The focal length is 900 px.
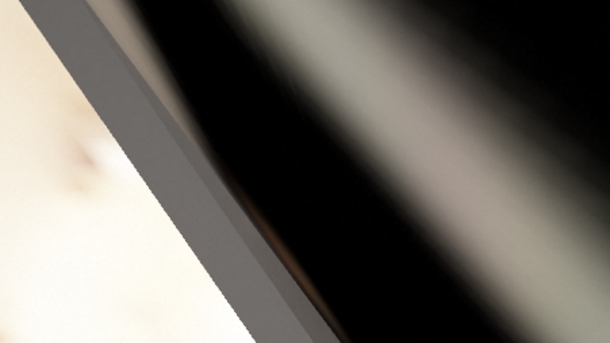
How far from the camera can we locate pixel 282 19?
25.10 inches

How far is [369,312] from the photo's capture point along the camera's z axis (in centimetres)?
115.0

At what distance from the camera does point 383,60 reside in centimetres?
48.7

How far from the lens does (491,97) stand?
1.257 feet

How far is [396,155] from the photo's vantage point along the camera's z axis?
1.897 ft

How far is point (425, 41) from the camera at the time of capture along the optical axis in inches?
16.33

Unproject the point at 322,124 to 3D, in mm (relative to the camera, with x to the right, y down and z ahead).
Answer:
(15, -37, 725)

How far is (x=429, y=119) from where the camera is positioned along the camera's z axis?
1.561 ft

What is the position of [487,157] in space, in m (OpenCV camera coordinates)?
(0.088, -0.007, 0.430)

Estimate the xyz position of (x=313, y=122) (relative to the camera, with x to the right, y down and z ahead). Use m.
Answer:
(0.008, -0.041, 0.752)

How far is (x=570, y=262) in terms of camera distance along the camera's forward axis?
41.3 centimetres

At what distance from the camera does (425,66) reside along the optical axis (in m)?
0.43

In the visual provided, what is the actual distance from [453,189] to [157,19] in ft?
2.80
